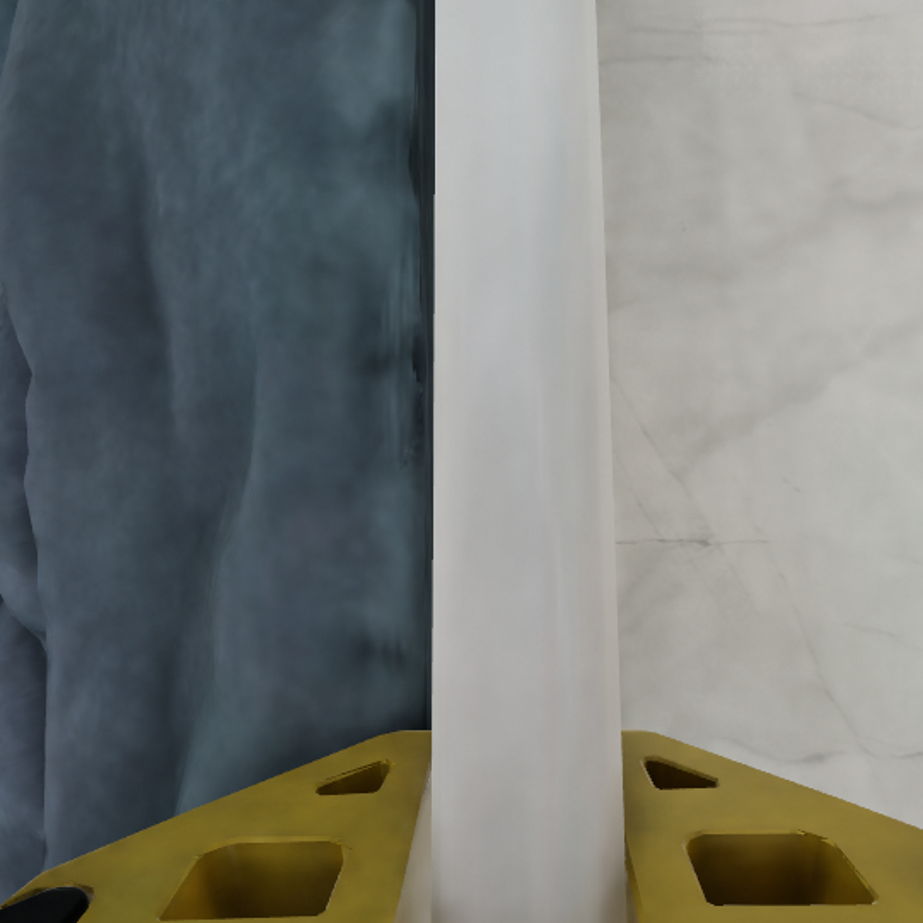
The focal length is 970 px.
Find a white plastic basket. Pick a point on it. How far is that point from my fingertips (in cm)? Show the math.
Where the fingertips would meet: at (514, 774), depth: about 9.4 cm
White plastic basket: at (490, 739), depth: about 6.4 cm
Forward = object depth - fingertip depth = 6.4 - 9.4 = -3.0 cm
Right of the fingertips: about -0.1 cm
Down from the fingertips: about -1.2 cm
Straight-line distance = sqrt(forward^2 + right^2 + down^2) = sqrt((-3.0)^2 + (-0.1)^2 + (-1.2)^2) = 3.2 cm
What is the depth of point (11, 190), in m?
0.12
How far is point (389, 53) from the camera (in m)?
0.09
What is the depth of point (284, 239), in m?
0.10
